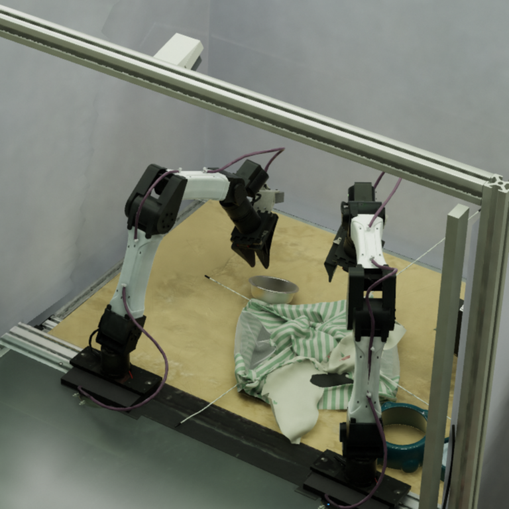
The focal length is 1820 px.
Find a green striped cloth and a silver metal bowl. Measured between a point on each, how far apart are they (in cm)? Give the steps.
Green striped cloth: pixel (293, 355), depth ≈ 399.2 cm
Silver metal bowl: pixel (269, 295), depth ≈ 412.1 cm
Difference across the image ≈ 13.9 cm
Depth difference = 412.1 - 399.2 = 12.9 cm
Total distance = sqrt(difference across the image^2 + depth difference^2) = sqrt(13.9^2 + 12.9^2) = 19.0 cm
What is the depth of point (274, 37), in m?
4.267
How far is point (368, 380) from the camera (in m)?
3.547
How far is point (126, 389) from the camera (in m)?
3.892
